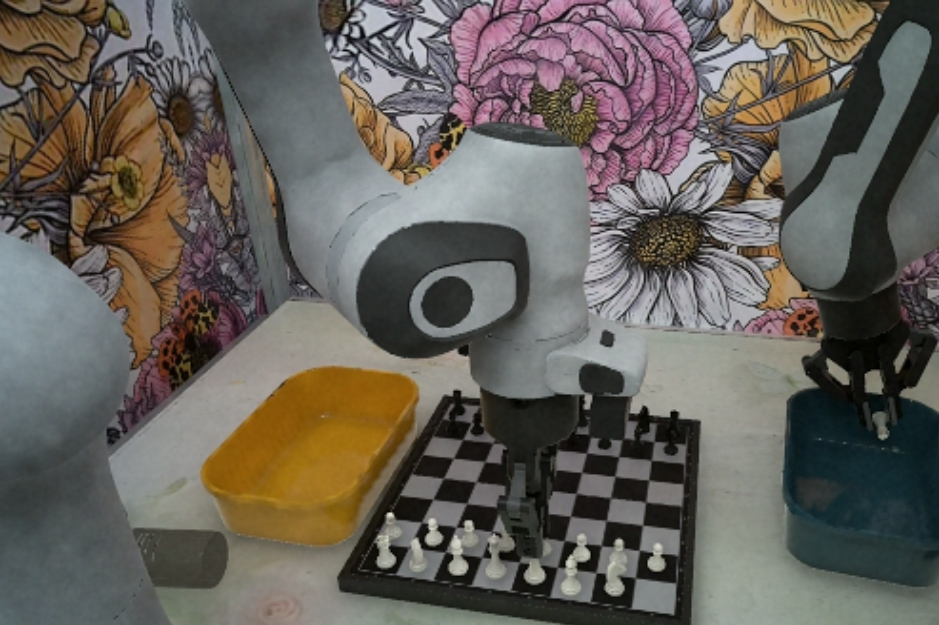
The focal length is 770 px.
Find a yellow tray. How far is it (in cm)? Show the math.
Pixel: (334, 477)
Edges: (240, 535), (401, 374)
Size in pixels = √((401 - 240)² + (535 - 374)²) = 228 px
Physical size ≈ 25.3 cm
Depth = focal length · physical size / size in pixels = 770 · 25.3 / 228 = 85.4 cm
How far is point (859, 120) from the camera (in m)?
0.516
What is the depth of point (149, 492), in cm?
82.6
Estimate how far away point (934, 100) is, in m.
0.474
